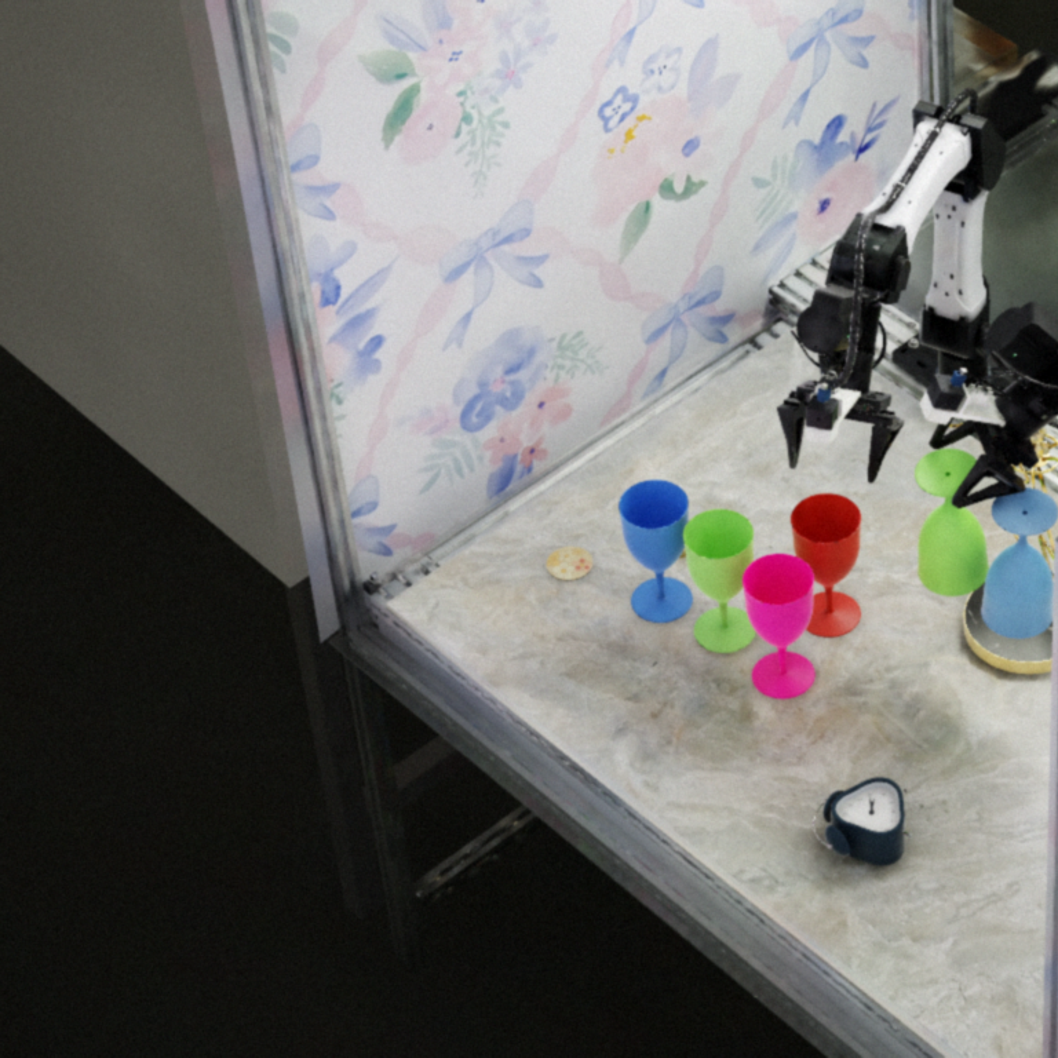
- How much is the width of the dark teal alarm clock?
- About 0.10 meters.
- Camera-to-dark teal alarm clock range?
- About 4.31 meters.
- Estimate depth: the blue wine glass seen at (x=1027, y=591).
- About 4.30 meters.
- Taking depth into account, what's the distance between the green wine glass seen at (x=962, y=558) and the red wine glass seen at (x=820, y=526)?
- About 0.23 meters.
